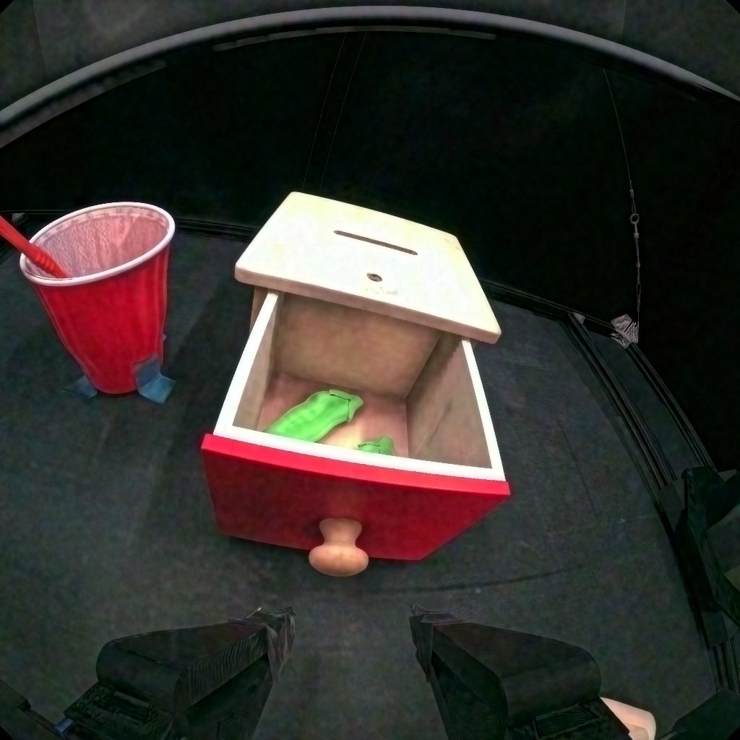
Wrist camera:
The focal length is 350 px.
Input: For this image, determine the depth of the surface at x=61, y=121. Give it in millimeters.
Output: 250 millimeters
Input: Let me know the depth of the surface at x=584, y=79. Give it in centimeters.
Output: 27.4 centimeters
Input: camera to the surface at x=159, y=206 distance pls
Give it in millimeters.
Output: 372 millimeters
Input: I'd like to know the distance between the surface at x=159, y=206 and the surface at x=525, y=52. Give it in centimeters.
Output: 49.2 centimeters
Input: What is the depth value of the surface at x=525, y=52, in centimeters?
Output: 26.2 centimeters
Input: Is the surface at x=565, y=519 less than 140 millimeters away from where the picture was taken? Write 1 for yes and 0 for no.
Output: 0
